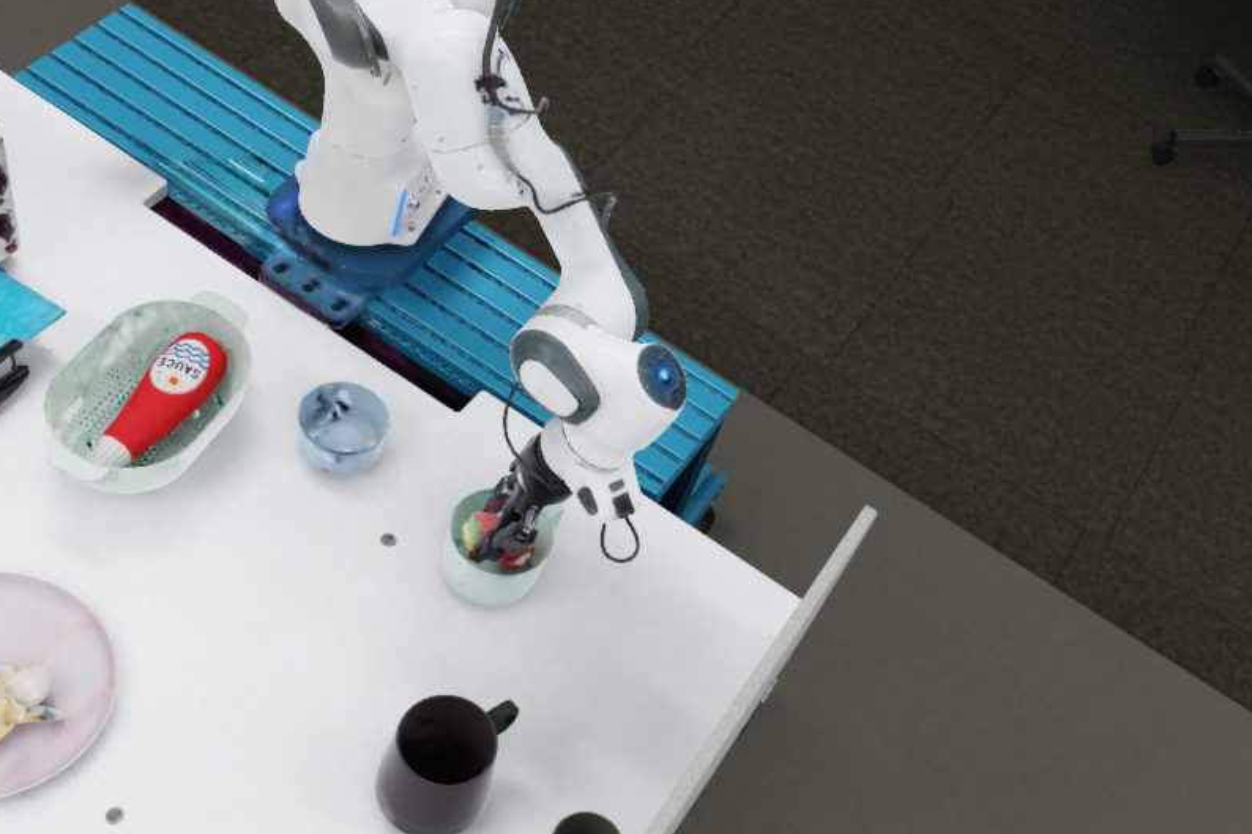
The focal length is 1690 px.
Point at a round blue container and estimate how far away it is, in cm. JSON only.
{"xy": [336, 445], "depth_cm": 208.5}
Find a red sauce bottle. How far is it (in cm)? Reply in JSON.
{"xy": [161, 407], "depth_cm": 197.6}
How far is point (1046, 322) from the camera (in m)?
3.433
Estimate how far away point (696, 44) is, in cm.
367.0
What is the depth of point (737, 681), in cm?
204.0
